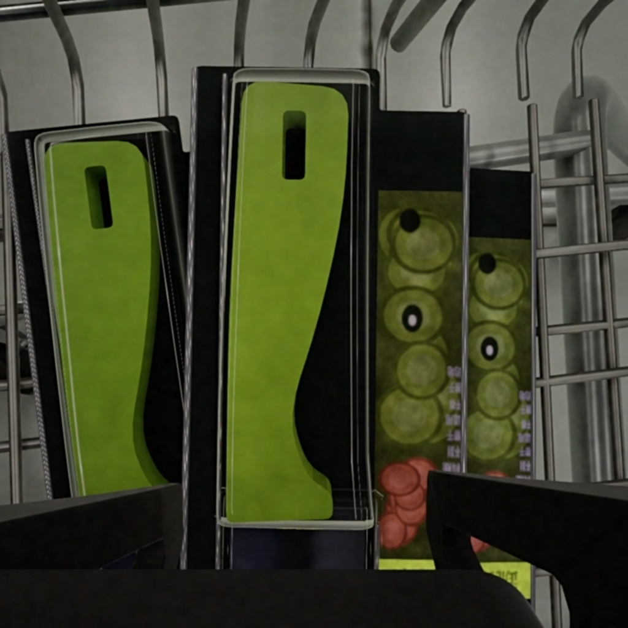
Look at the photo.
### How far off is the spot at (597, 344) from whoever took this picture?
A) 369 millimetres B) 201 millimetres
B

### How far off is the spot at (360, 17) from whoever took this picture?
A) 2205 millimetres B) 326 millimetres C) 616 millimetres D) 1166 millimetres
C

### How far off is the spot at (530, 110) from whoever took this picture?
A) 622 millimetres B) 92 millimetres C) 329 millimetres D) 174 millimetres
D

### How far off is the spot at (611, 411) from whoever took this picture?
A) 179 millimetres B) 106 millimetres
A

